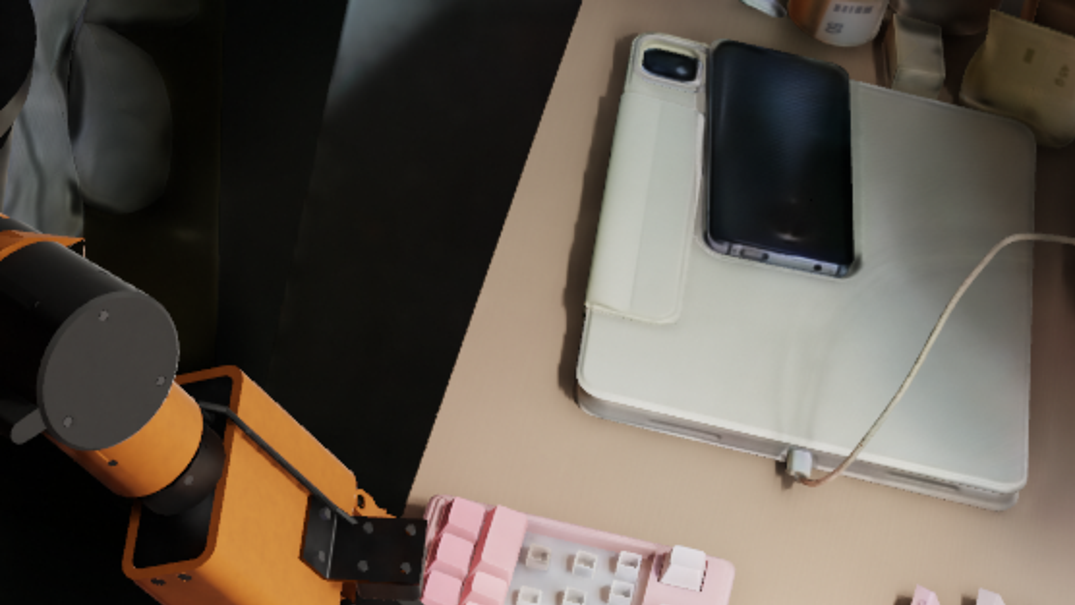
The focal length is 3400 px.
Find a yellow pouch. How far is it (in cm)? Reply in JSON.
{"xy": [1058, 66], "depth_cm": 178.5}
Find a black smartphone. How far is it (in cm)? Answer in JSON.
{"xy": [782, 157], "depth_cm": 172.0}
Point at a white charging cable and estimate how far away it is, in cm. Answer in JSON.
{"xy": [797, 460], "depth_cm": 158.9}
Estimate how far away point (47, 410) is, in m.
1.049
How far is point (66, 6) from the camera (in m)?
2.514
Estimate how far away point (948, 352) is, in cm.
165.9
